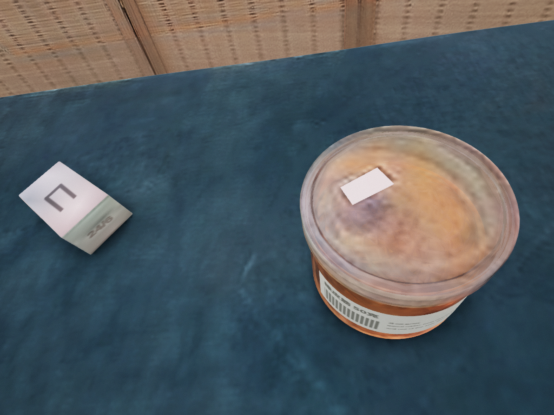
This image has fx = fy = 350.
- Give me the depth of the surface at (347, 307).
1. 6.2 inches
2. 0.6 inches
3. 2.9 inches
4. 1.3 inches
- 1.
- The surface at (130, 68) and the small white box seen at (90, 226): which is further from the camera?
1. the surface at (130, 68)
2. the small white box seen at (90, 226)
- 1.
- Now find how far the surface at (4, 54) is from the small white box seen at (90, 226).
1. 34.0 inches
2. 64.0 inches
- 1.
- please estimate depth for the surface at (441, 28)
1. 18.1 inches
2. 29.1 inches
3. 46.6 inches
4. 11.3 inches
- 2.
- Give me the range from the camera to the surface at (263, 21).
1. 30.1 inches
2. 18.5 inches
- 1.
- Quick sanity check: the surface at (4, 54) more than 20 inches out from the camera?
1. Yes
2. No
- 1.
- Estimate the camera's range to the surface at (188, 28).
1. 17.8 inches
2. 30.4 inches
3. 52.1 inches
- 2.
